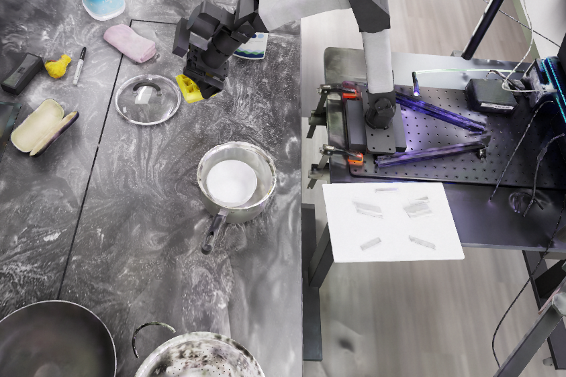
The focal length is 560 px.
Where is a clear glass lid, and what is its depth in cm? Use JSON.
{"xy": [160, 103], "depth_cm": 143.0}
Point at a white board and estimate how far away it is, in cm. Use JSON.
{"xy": [370, 235], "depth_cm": 125.5}
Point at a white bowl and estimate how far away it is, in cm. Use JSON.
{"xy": [233, 185], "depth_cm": 132.9}
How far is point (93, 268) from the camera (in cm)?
118.8
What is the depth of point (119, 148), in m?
1.370
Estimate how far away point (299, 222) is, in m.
1.295
